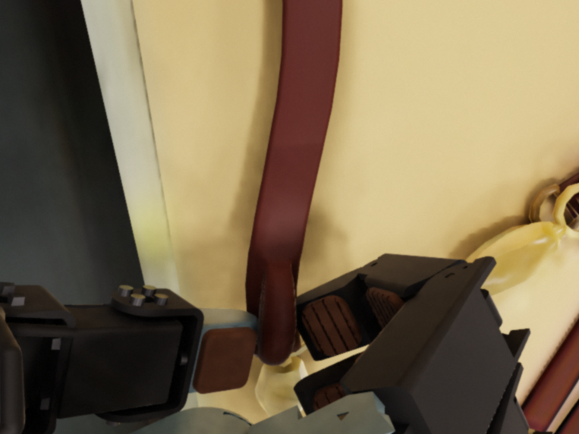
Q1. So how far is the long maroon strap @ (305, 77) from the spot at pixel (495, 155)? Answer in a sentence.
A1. The Euclidean distance from the long maroon strap @ (305, 77) to the spot at pixel (495, 155) measures 7.8 cm.

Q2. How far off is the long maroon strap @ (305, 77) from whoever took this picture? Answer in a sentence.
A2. The long maroon strap @ (305, 77) is at a depth of 16.1 cm.

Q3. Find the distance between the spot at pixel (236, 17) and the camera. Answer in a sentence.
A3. The spot at pixel (236, 17) is at a depth of 16.5 cm.

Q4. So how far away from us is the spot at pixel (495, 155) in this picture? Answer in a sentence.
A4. The camera's distance to the spot at pixel (495, 155) comes out to 19.8 cm.

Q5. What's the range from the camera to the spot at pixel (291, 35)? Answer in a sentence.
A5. Relative to the camera, the spot at pixel (291, 35) sits at a depth of 15.6 cm.

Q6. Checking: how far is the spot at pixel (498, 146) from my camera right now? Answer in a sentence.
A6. The camera is separated from the spot at pixel (498, 146) by 19.6 cm.

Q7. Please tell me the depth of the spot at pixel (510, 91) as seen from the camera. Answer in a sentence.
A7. Looking through the camera, the spot at pixel (510, 91) is about 18.7 cm away.

